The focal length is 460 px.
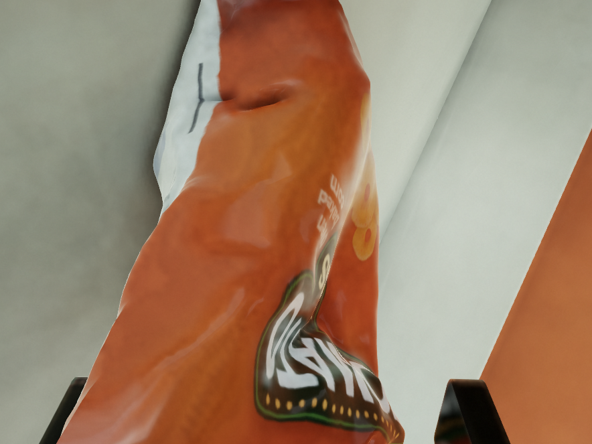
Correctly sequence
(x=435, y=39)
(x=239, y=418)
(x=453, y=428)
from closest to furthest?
(x=239, y=418)
(x=453, y=428)
(x=435, y=39)

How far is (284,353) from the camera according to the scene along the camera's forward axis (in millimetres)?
94

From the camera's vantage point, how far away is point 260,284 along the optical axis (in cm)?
6.8

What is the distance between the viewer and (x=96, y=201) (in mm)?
108

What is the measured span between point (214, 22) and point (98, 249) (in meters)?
0.061

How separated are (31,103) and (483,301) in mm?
317

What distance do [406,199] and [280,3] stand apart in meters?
0.274

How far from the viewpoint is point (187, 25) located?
0.365 ft

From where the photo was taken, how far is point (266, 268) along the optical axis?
0.233ft

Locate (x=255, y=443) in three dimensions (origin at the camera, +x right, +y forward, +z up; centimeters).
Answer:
(-0.6, 7.1, -3.4)

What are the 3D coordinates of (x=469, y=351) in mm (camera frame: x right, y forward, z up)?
(125, 328, -93)

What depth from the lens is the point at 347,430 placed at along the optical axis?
9.6cm

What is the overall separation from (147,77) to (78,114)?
1.9cm

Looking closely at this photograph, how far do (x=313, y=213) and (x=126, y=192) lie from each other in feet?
0.180

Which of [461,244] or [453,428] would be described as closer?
[453,428]

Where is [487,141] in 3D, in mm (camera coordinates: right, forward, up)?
(147, 352, 62)

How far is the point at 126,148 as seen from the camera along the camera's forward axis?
0.360 feet

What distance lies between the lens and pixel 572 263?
13.02 inches

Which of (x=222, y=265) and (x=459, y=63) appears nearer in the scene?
(x=222, y=265)

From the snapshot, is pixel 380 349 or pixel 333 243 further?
pixel 380 349

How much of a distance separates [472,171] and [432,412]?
18.1 centimetres

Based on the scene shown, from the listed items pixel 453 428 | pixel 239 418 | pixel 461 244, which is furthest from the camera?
pixel 461 244

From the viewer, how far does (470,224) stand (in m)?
0.345
